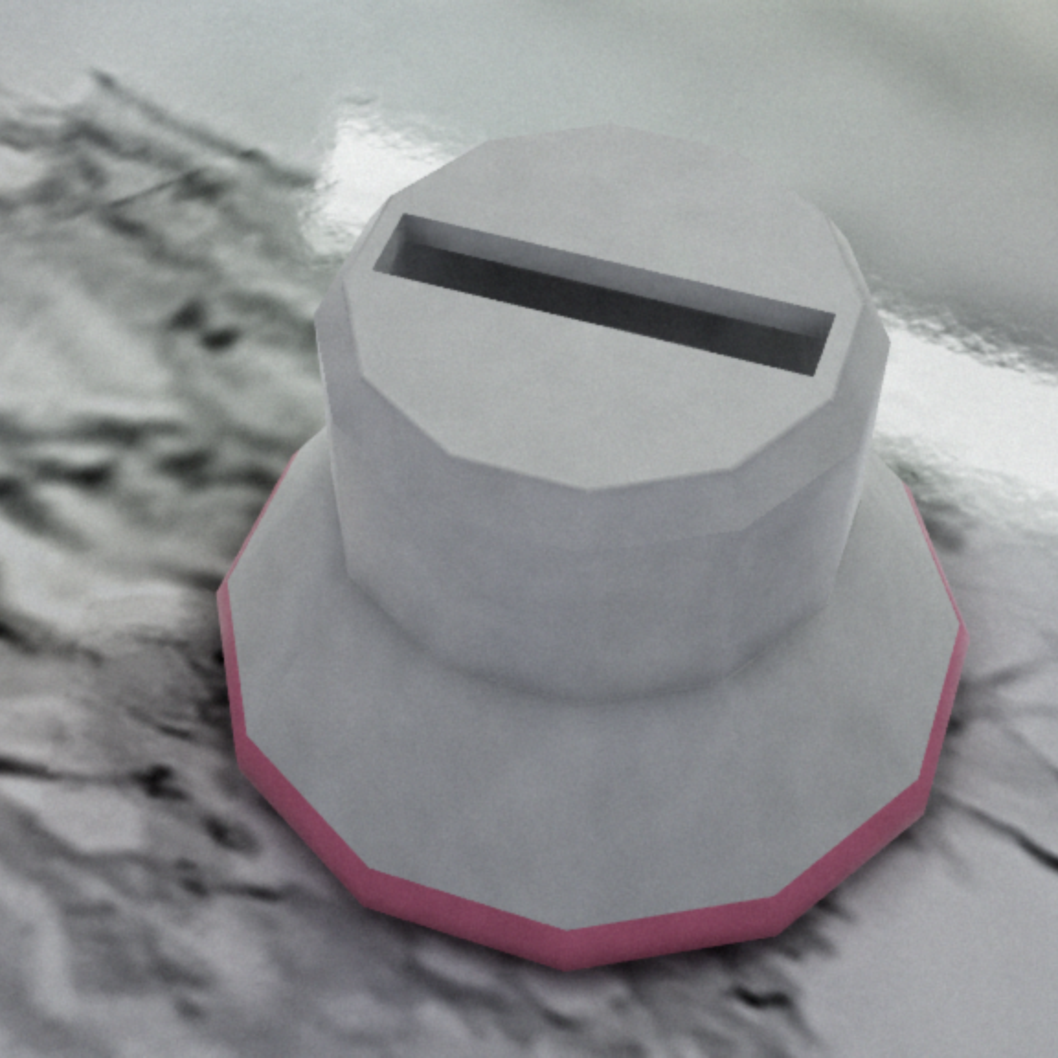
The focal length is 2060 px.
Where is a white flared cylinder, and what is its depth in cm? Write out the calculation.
Position in the image: (695, 686)
Endpoints: (491, 947), (745, 158)
Size in the image = sqrt((745 - 491)^2 + (947 - 158)^2) = 829 px
Real size: about 6.8 cm
Depth = focal length * real size / size in the image = 2060 * 6.8 / 829 = 16.9 cm
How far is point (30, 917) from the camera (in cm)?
17.8
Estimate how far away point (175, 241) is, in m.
0.231
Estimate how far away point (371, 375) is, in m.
0.154
